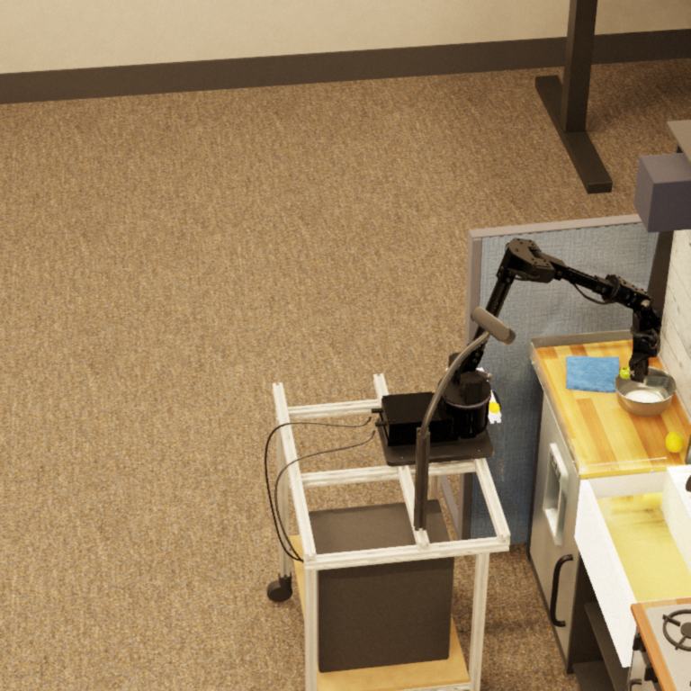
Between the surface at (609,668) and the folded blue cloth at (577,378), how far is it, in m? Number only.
0.56
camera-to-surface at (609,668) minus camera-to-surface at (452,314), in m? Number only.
-1.25
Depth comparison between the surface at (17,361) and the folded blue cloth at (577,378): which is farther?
surface at (17,361)
